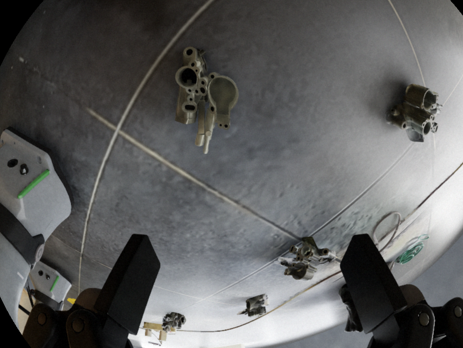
Would the gripper have to move left or right to meet the grey carburetor at pixel 417,121?
[1] left
[2] right
Answer: 2
how far to strafe and how far to raise or lower to aim at the surface at 180,78
[1] 6.4 cm left, 7.4 cm up
[2] 6.4 cm right, 7.4 cm down
[3] 6.4 cm right, 7.4 cm up
[4] 6.4 cm left, 7.4 cm down
Answer: 1
To center the gripper on the surface at 188,61, go left or right?
[1] left
[2] right
Answer: 1
How far does the surface at 301,267 sit to either side of the jaws?
[1] 12.1 cm left
[2] 12.1 cm right
Answer: 2
Looking down the gripper's axis, how far ahead of the tips is the grey carburetor at pixel 417,121?
[1] 8.4 cm
[2] 15.2 cm
Answer: 2
Would you say the end effector should go up or down, in its camera view, to point directly at the grey carburetor at pixel 417,121?
[1] up
[2] down
Answer: 1
How far forward is the surface at 301,267, measured from the fingertips along where the gripper points?
[1] 31.9 cm
[2] 18.0 cm
Answer: 2
